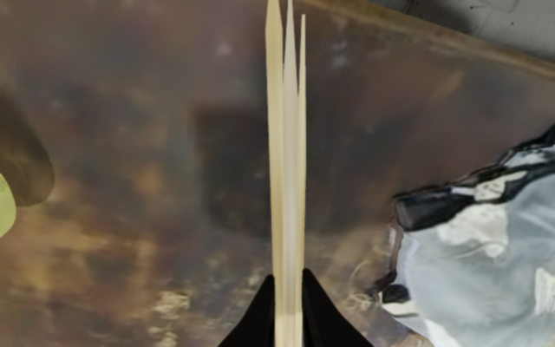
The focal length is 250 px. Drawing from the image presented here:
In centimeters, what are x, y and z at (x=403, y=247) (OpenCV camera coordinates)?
(7.3, 4.3, 14.6)

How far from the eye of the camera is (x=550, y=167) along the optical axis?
11.8 cm

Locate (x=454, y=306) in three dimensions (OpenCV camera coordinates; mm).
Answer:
(95, 71, 134)

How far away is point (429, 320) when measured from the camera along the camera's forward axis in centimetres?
14.2

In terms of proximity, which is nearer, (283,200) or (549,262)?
(283,200)

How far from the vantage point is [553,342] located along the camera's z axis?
133mm

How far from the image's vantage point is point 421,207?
12.9 centimetres

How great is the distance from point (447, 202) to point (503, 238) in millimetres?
29

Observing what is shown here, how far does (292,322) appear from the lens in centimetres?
11.3

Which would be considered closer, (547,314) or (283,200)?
(283,200)

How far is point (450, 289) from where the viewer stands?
134mm

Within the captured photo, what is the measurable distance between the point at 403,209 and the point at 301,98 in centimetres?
9.4

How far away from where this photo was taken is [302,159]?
79 millimetres

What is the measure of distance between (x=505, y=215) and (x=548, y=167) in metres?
0.03

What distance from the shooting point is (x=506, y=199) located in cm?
12.4

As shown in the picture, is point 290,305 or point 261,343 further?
point 290,305

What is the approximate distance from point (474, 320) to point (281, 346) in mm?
101
